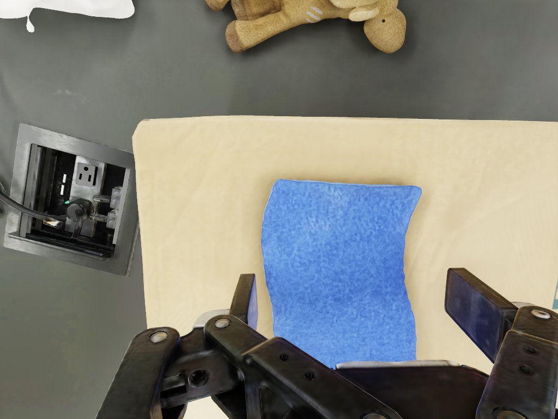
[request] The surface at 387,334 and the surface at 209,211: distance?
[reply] Approx. 10.6 cm.
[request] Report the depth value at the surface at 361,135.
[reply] Approx. 16.4 cm.
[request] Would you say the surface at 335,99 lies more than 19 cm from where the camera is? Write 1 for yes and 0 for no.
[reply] 1
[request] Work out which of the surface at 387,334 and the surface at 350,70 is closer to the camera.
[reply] The surface at 387,334.
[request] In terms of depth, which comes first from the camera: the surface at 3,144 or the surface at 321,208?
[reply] The surface at 321,208.
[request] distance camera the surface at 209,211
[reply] Approx. 17.1 cm.
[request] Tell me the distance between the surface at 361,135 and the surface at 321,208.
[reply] Approx. 4.1 cm.
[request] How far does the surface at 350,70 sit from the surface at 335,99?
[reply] Approx. 3.6 cm.
